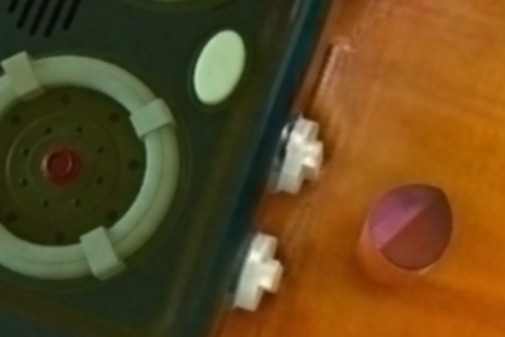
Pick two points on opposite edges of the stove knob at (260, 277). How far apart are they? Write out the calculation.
Real size ≈ 2.8 cm
Endpoints: (251, 310), (273, 237)
Apparent size = √((273 − 251)² + (310 − 237)²) = 76 px
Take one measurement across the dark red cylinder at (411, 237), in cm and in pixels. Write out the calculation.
Real size ≈ 2.8 cm
Endpoints: (365, 223), (446, 249)
Apparent size = √((446 − 365)² + (249 − 223)²) = 85 px
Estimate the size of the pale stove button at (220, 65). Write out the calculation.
Real size ≈ 2.9 cm
Endpoints: (202, 102), (237, 32)
Apparent size = √((237 − 202)² + (102 − 32)²) = 78 px
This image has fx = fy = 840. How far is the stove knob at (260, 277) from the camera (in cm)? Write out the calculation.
Distance = focal length × real size ÷ apparent size = 840 × 2.8 ÷ 76 = 30.9 cm
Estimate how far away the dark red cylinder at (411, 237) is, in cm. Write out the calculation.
Distance = focal length × real size ÷ apparent size = 840 × 2.8 ÷ 85 = 27.7 cm
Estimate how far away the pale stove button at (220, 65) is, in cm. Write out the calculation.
Distance = focal length × real size ÷ apparent size = 840 × 2.9 ÷ 78 = 31.2 cm
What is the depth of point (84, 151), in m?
0.299
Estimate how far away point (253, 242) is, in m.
0.307
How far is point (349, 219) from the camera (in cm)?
33.7
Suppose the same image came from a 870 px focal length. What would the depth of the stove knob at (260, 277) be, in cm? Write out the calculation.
Distance = focal length × real size ÷ apparent size = 870 × 2.8 ÷ 76 = 32.1 cm
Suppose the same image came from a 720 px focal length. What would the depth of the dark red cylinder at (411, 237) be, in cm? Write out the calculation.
Distance = focal length × real size ÷ apparent size = 720 × 2.8 ÷ 85 = 23.7 cm
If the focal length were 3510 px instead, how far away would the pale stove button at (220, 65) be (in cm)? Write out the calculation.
Distance = focal length × real size ÷ apparent size = 3510 × 2.9 ÷ 78 = 130.5 cm
